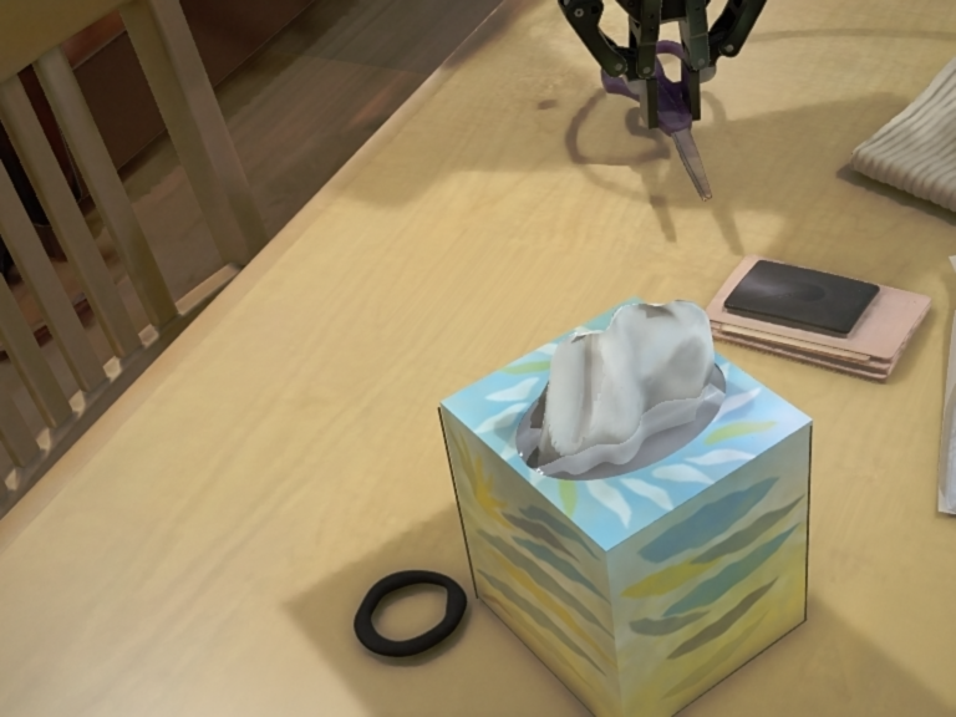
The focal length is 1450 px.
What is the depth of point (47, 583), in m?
0.741
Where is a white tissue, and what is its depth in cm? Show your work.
Pixel: (583, 410)
Opposite edges: (530, 424), (710, 327)
Apparent size = √((710 − 530)² + (424 − 327)²) = 204 px
True size ≈ 8.4 cm
Depth = focal length × true size / apparent size = 1450 × 8.4 / 204 = 59.7 cm
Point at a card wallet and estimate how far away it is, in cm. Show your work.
Pixel: (804, 326)
Opposite edges: (718, 292), (909, 340)
Apparent size = √((909 − 718)² + (340 − 292)²) = 197 px
True size ≈ 11.3 cm
Depth = focal length × true size / apparent size = 1450 × 11.3 / 197 = 83.2 cm
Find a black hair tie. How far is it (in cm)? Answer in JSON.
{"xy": [453, 589], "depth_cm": 69.9}
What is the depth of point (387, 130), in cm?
104.6
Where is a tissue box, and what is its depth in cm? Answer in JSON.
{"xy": [710, 548], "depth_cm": 58.7}
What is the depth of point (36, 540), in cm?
76.5
